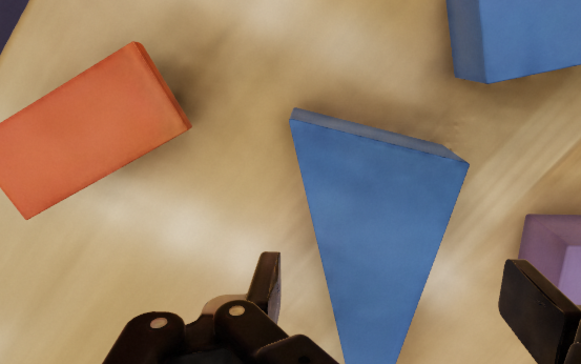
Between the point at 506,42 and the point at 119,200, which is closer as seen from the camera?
the point at 506,42

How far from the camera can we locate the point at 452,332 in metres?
0.233

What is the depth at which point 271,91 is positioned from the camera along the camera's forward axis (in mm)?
201

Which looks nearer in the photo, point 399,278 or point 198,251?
point 399,278

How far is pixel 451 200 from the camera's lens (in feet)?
0.569

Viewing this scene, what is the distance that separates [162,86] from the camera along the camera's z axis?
6.37 inches

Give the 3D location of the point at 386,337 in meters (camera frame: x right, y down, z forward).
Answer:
(0.043, 0.070, 0.193)

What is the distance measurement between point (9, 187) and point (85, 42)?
0.072 metres

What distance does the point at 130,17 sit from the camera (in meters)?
0.195

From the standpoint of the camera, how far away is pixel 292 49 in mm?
196

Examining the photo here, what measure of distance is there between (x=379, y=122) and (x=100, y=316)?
7.17 inches

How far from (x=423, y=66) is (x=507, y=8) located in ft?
0.156

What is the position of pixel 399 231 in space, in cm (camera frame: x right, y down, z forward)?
(4.6, 2.1, 17.8)

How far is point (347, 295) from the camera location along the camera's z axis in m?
0.188

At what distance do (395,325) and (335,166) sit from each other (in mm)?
78

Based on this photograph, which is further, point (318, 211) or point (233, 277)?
point (233, 277)

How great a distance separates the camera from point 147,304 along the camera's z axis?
0.237 meters
